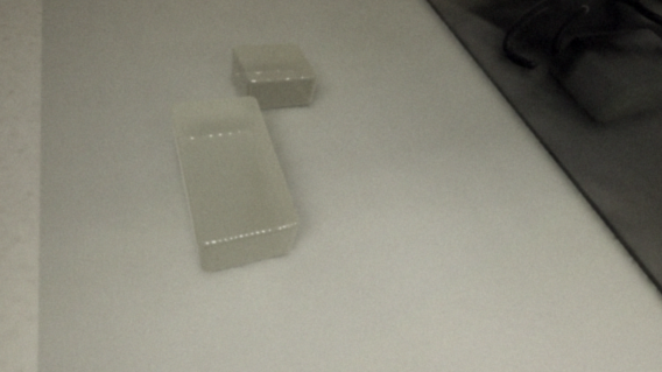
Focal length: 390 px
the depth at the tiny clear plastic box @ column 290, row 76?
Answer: Roughly 179 millimeters.
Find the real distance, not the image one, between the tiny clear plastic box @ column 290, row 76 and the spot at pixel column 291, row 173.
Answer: Roughly 46 millimeters.
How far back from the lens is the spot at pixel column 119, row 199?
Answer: Roughly 145 millimeters.
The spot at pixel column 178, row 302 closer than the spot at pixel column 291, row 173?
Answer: Yes.
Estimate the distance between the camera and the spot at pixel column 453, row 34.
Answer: Roughly 269 millimeters.
